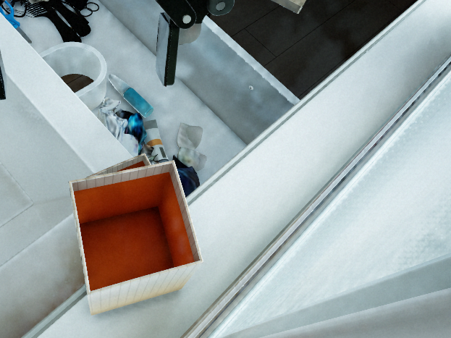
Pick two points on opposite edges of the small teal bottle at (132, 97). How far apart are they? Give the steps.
Actual size ≈ 12.0 cm
Edge pixels: (108, 74), (150, 114)
Size in pixels = sqrt((150 - 108)^2 + (114 - 74)^2) = 58 px
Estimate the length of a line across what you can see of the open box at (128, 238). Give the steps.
Actual size ≈ 7.0 cm
Edge pixels: (79, 248), (193, 225)
Size in pixels = sqrt((193 - 79)^2 + (248 - 225)^2) = 116 px
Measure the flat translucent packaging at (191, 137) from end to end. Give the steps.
Actual size ≈ 5.0 cm
Edge pixels: (177, 134), (201, 139)
Size in pixels = sqrt((201 - 177)^2 + (139 - 134)^2) = 25 px
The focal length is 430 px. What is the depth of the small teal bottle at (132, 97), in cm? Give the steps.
Distance from the camera = focal length * actual size / size in pixels = 430 * 12.0 / 58 = 89.0 cm
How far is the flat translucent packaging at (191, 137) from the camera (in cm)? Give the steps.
Distance from the camera = focal length * actual size / size in pixels = 430 * 5.0 / 25 = 86.0 cm
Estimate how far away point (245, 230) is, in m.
0.371
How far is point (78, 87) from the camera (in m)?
1.584
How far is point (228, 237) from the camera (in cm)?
36.4
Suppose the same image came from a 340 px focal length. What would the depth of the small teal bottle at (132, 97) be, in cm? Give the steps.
Distance from the camera = focal length * actual size / size in pixels = 340 * 12.0 / 58 = 70.3 cm
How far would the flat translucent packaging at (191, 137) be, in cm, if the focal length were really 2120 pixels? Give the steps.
Distance from the camera = focal length * actual size / size in pixels = 2120 * 5.0 / 25 = 424.0 cm
